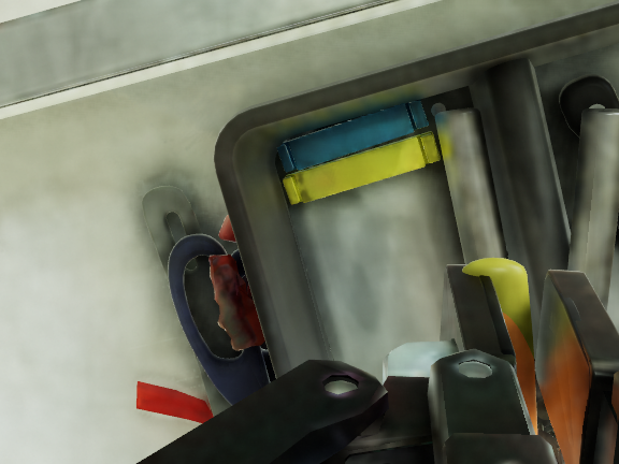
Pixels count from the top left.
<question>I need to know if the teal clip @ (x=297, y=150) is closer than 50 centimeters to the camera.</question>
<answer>yes</answer>
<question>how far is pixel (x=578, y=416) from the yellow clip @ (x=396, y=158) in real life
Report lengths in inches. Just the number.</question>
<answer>9.6</answer>
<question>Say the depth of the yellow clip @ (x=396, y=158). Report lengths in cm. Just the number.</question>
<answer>37.3</answer>
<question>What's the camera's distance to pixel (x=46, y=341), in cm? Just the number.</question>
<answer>42.2</answer>
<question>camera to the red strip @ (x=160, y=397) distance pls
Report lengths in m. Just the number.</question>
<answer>0.422</answer>
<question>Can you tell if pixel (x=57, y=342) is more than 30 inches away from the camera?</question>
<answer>no</answer>
